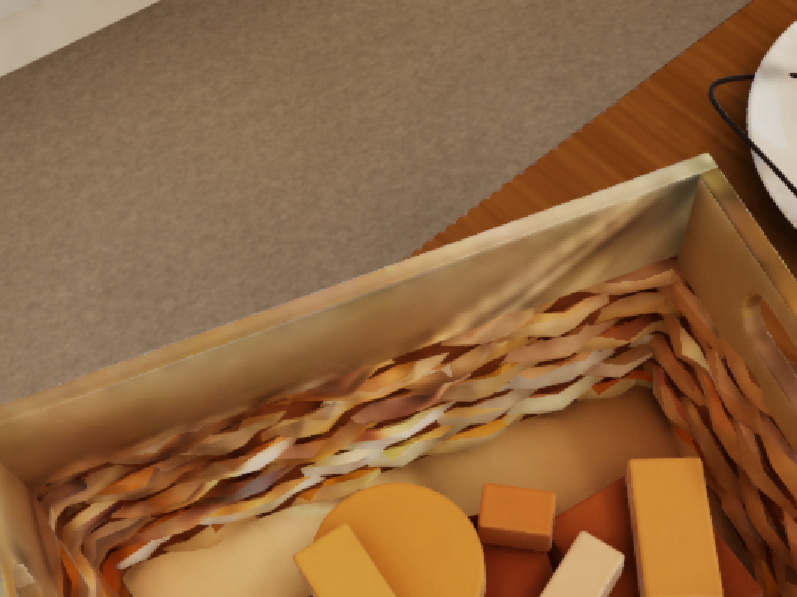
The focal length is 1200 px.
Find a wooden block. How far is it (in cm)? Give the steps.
Location: (666, 527)
Edges: (632, 534), (711, 524)
Size in the image = sqrt((711 - 632)^2 + (534 - 524)^2) = 80 px
Real size ≈ 3.1 cm
Depth = focal length * real size / size in the image = 1200 * 3.1 / 80 = 46.5 cm
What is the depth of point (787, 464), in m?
0.471
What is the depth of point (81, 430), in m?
0.475
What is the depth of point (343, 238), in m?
1.591
